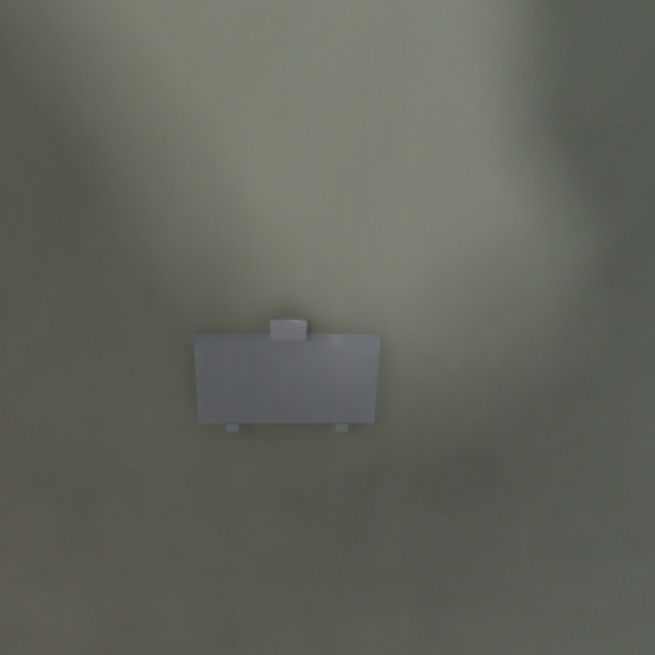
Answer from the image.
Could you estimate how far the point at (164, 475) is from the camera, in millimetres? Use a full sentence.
From where the picture was taken, the point at (164, 475) is about 165 mm away.
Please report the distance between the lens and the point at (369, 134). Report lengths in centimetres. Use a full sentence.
Relative to the camera, the point at (369, 134) sits at a depth of 13.8 cm.
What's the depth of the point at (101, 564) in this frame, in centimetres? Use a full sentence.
Relative to the camera, the point at (101, 564) sits at a depth of 17.4 cm.
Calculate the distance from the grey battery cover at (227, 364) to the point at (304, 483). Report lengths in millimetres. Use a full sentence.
The vector from the grey battery cover at (227, 364) to the point at (304, 483) has a length of 52 mm.
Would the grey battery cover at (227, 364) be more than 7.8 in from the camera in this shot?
no
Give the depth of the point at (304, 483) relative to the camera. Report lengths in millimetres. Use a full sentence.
The distance from the camera to the point at (304, 483) is 171 mm.
